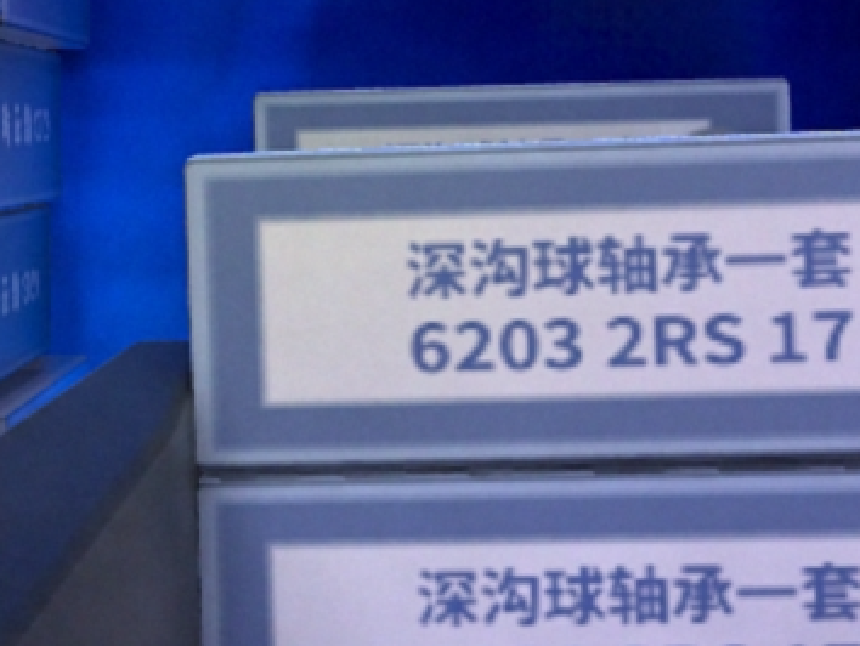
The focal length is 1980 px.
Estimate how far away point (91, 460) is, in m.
0.089
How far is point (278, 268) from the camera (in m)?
0.099
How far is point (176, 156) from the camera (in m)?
0.214
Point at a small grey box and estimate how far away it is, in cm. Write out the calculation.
Location: (351, 270)
Opposite edges: (640, 138), (649, 461)
Span in the image = √((649 − 640)² + (461 − 138)²) = 323 px
Real span ≈ 1.6 cm
Distance = focal length × real span / span in the image = 1980 × 1.6 / 323 = 9.8 cm
